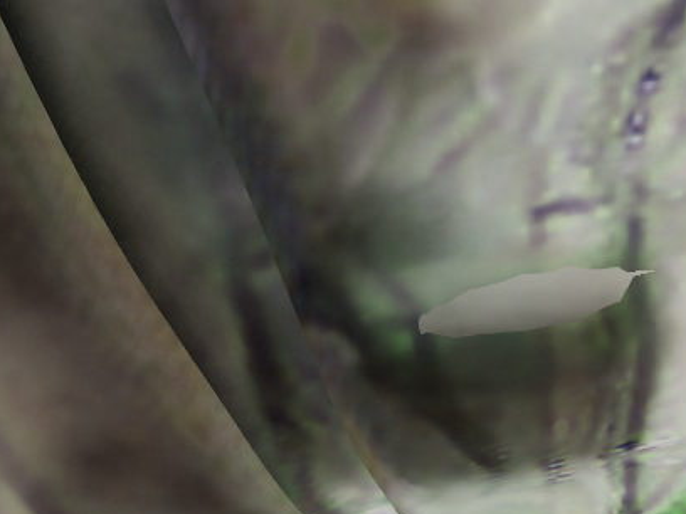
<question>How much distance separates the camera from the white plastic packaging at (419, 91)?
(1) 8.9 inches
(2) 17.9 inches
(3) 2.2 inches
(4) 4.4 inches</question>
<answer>4</answer>
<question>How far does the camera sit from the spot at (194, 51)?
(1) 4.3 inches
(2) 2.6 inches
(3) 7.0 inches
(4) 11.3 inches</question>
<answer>1</answer>
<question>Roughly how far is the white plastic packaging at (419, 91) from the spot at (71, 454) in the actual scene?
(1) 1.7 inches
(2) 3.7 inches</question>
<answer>2</answer>
